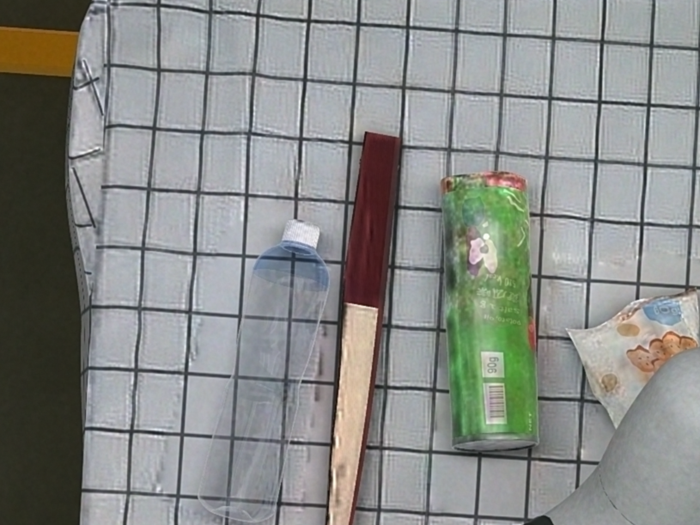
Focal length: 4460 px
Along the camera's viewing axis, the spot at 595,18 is 348 cm out.
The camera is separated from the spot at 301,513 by 341 cm.
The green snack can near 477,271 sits 338 cm from the camera.
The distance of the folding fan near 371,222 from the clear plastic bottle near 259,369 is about 16 cm.
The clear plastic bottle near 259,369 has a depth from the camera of 337 cm.
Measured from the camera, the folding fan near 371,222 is 344 cm away.
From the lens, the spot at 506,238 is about 338 cm away.
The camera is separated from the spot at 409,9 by 348 cm.
